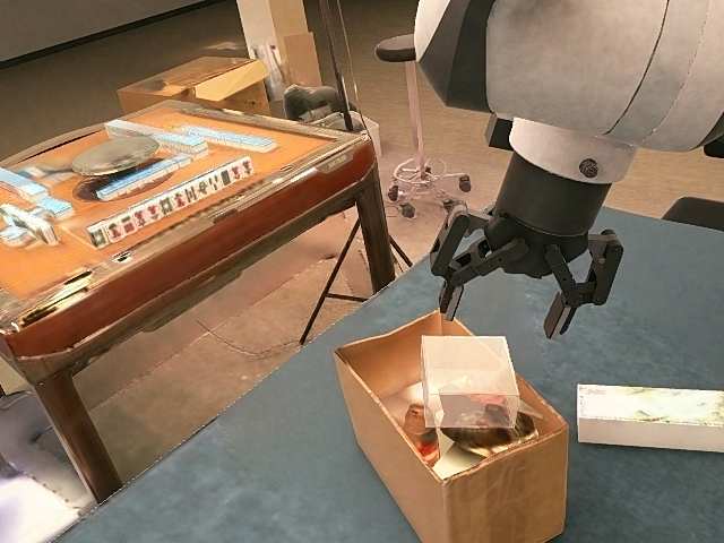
(1) Distance of the clear plastic box at pixel <453, 396> from camera < 30 centimeters?
Solution: no
(2) I want the one farther from the camera, the point at <58, 226> or the point at <534, 218>.
Solution: the point at <58, 226>
(3) Please tell me the depth of the point at <448, 539> as seen from the camera.
Solution: 59.7 centimeters
(4) What distance is the point at <234, 417> from the camera at?
Solution: 88.7 centimeters
(5) How far apart are the point at <234, 417> and the clear plastic box at pixel <453, 396> in real space, point to point?
Solution: 40.4 centimeters
(6) Under 20 centimeters from the camera, the point at <517, 265>?
Solution: no
(7) Please report the distance between the lens and the point at <236, 539>.
Solution: 72.3 centimeters
(8) how far is it the point at <534, 218> to the point at <598, 173>
Solution: 5.5 centimeters
